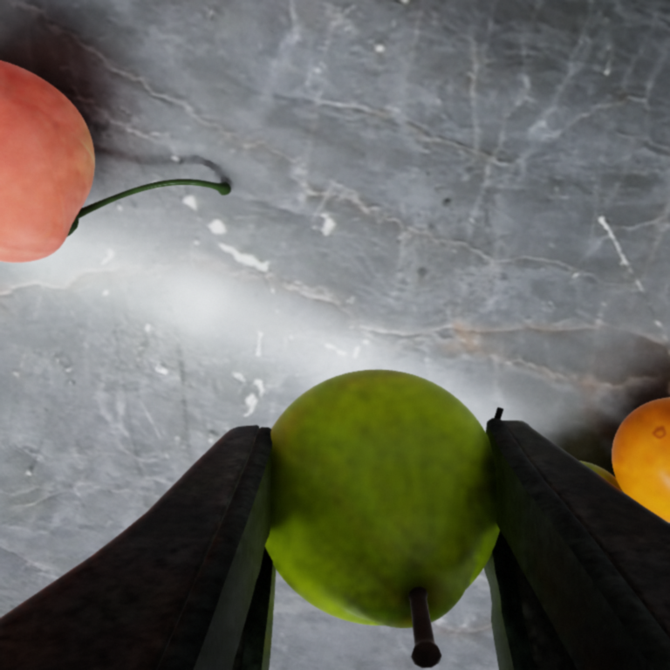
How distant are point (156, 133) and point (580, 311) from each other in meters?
0.117

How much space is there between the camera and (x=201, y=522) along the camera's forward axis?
7.1cm

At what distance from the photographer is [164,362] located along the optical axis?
0.218 m

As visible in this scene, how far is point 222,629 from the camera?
0.060 metres

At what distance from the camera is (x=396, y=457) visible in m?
0.088

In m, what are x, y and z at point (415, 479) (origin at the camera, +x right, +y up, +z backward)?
(0.009, -0.016, -0.086)

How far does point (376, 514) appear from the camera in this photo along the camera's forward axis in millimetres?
83

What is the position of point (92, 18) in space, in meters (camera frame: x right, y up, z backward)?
(-0.056, 0.072, -0.179)

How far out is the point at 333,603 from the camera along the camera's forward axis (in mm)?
90

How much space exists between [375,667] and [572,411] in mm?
115

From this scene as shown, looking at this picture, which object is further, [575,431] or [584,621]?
[575,431]

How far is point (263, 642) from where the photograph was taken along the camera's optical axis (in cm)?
8.9

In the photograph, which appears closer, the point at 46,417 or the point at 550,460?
the point at 550,460

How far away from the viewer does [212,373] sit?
0.219 m

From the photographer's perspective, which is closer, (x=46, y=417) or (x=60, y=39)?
(x=60, y=39)

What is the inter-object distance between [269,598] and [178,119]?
0.426ft

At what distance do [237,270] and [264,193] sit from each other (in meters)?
0.022
